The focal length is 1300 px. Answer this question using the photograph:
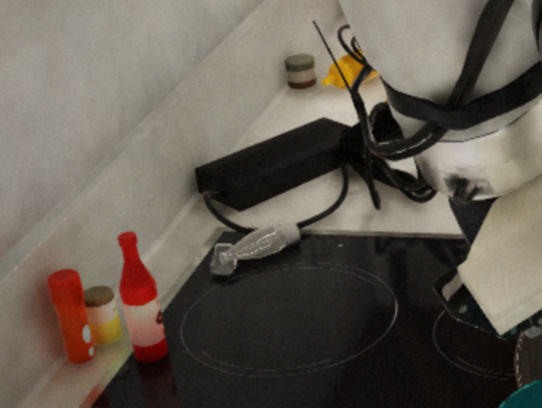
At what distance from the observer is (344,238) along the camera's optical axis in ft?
3.798

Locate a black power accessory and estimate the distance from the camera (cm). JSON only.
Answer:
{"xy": [311, 160], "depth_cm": 128.0}

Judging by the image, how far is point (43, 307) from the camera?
1.021 metres

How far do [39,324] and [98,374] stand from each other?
2.36 inches

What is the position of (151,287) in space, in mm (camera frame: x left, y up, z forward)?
(90, -63, 992)

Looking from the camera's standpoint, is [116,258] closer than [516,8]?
No

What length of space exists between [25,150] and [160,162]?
0.207 meters

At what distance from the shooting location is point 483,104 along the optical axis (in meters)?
0.618

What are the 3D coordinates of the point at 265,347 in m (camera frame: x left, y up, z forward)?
(0.004, -0.112, 1.009)

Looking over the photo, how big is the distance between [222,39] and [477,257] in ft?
2.622

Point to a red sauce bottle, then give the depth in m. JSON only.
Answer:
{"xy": [148, 337], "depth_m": 1.004}

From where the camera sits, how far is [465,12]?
0.583 m

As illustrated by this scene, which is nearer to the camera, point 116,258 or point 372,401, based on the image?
point 372,401

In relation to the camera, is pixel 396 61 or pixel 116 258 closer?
pixel 396 61

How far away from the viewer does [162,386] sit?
0.980m

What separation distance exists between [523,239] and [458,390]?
0.999 feet

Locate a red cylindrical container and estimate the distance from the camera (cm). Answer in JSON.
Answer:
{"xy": [74, 325], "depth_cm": 101.9}

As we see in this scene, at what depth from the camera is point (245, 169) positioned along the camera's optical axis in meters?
1.267

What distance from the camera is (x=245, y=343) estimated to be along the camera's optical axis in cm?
101.9

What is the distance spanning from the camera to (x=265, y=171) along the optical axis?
1258mm
